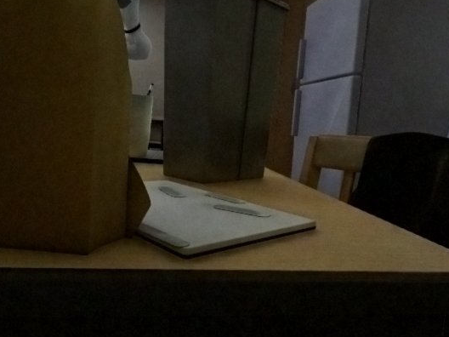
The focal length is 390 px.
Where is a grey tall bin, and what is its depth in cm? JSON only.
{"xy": [226, 98], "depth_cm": 71.5}
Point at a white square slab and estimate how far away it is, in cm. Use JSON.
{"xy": [210, 221], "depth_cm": 41.1}
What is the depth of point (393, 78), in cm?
195.8
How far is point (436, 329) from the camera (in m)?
0.338
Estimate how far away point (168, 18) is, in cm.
74.2
